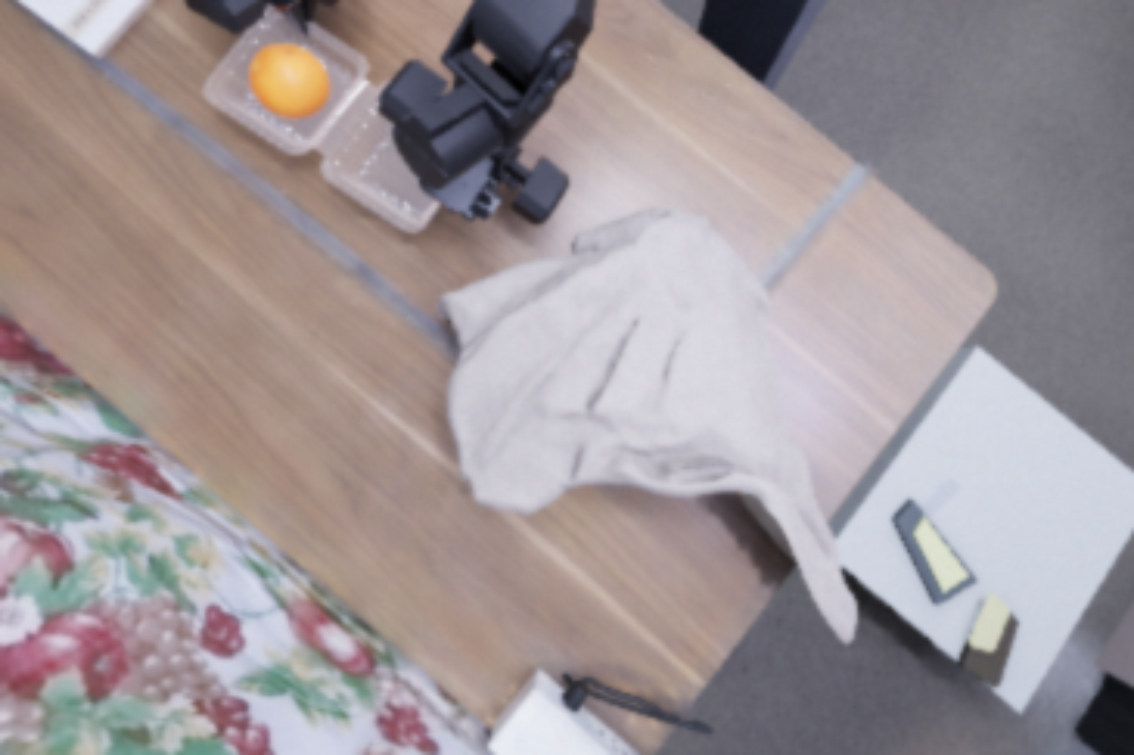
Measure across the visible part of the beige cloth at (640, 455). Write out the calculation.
True size ≈ 28.9 cm
Edges: (478, 503), (782, 415)
Size in the image = sqrt((782 - 478)^2 + (503 - 415)^2) = 316 px
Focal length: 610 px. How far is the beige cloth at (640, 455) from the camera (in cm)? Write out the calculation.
Distance from the camera = focal length * true size / size in the image = 610 * 28.9 / 316 = 55.8 cm
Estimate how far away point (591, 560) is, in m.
0.66
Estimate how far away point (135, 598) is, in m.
0.47
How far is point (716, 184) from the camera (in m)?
0.71
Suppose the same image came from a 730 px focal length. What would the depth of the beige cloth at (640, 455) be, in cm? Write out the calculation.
Distance from the camera = focal length * true size / size in the image = 730 * 28.9 / 316 = 66.8 cm
